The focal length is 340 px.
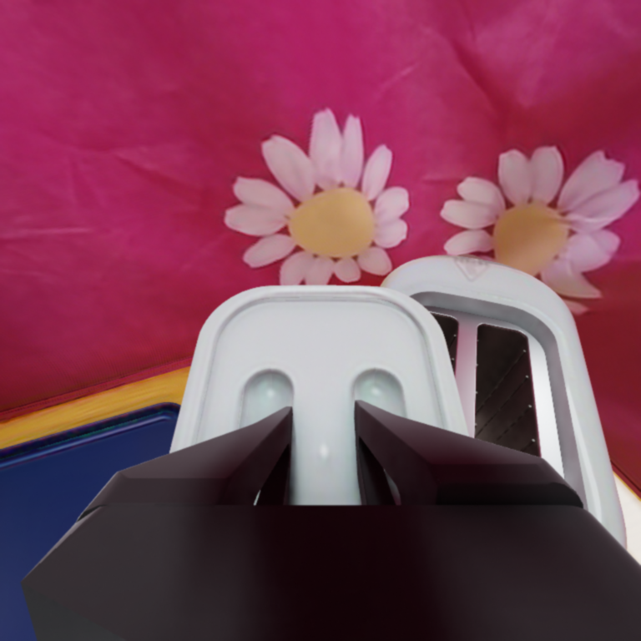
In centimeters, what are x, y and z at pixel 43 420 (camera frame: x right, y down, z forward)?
(-28.5, 10.3, 34.8)

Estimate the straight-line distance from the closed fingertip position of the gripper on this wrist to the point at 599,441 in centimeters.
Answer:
13.4

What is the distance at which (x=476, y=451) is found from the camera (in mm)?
55

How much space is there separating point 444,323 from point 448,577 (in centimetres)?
21.4

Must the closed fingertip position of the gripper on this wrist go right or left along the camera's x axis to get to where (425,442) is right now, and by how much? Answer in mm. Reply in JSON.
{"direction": "right", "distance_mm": 18}

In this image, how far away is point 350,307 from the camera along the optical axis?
0.498 ft

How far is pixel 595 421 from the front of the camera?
164 mm

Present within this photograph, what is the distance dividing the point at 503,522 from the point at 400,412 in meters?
0.09

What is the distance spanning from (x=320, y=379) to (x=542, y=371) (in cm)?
14.5

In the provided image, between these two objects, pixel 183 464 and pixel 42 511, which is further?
pixel 42 511

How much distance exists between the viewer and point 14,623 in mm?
237

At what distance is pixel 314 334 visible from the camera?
14.4 cm

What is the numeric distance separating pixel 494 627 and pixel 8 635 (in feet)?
1.17

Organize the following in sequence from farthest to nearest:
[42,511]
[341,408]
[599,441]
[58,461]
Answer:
[58,461] > [42,511] > [599,441] > [341,408]

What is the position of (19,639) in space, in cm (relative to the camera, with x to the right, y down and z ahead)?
(-20.5, 21.8, 23.1)

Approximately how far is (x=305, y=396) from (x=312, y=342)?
24mm

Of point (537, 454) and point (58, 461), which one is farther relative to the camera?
point (58, 461)

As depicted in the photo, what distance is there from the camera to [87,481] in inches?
11.91

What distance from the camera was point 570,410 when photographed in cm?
16.6

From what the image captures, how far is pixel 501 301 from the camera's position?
0.22 metres

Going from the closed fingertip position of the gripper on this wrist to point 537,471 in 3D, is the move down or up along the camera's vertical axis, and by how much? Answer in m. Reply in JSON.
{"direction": "up", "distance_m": 0.016}

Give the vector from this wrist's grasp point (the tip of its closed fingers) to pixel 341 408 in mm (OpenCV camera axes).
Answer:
(7, -4, 1)

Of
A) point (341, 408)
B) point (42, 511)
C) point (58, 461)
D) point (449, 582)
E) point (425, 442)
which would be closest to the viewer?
point (449, 582)

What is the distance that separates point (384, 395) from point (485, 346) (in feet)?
0.45

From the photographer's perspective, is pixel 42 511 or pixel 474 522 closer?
pixel 474 522

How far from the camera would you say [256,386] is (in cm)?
13.6

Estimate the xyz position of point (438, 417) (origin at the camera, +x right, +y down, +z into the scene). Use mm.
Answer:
(43, 35, 123)
